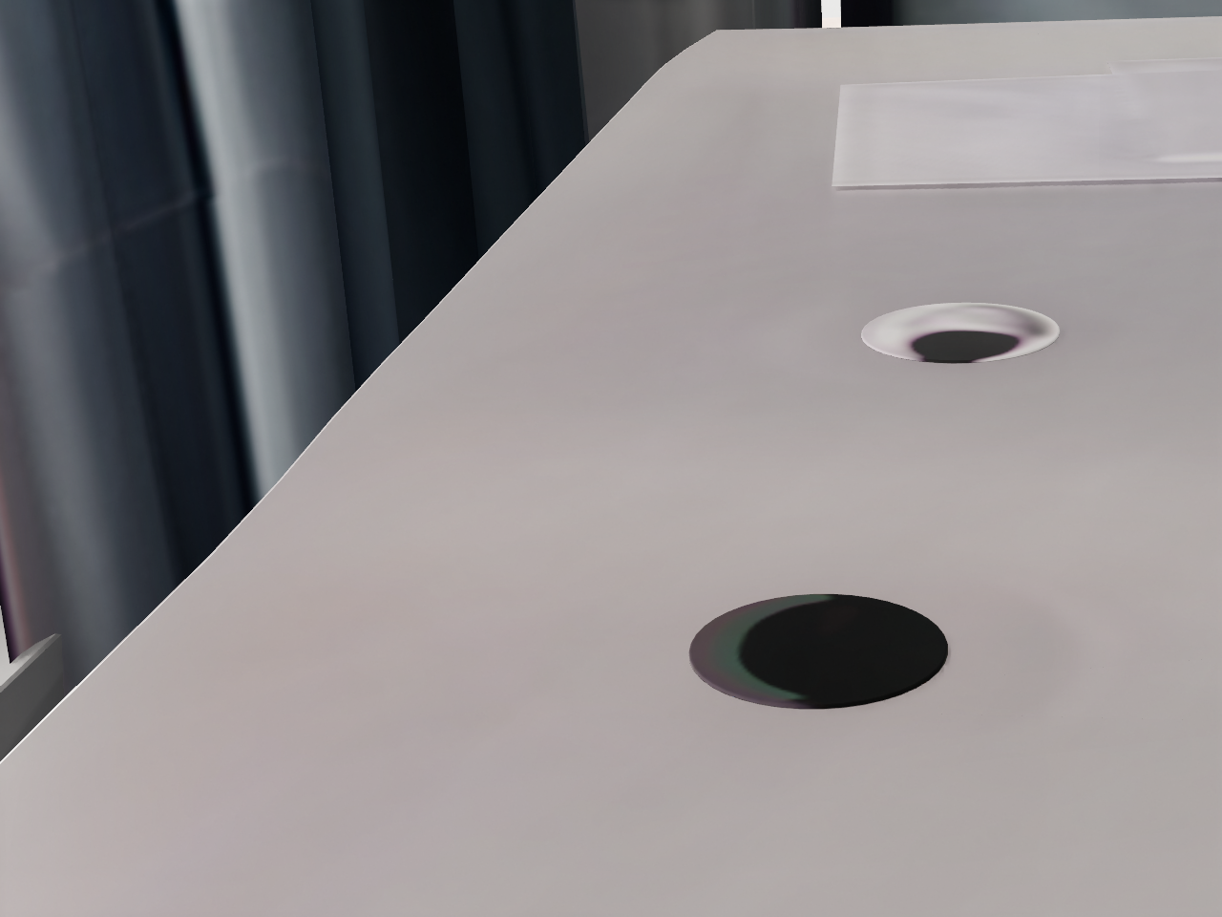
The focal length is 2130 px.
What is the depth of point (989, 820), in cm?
33.8
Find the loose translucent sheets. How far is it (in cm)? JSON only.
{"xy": [1151, 105], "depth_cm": 83.0}
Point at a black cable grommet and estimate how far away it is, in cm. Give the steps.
Position in the image: (780, 631)
Opposite edges: (689, 651), (948, 651)
Span in pixels = 948 - 689 = 259 px
Real span ~ 4.8 cm
Depth = focal length * real span / span in pixels = 2130 * 4.8 / 259 = 39.5 cm
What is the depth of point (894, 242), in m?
0.671
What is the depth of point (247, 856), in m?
0.342
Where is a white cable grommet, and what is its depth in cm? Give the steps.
Position in the image: (901, 339)
Opposite edges: (862, 333), (1059, 333)
Span in pixels = 1059 - 862 = 197 px
Real span ~ 5.3 cm
Depth = focal length * real span / span in pixels = 2130 * 5.3 / 197 = 57.3 cm
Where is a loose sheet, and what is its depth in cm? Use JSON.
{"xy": [1157, 68], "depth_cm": 90.0}
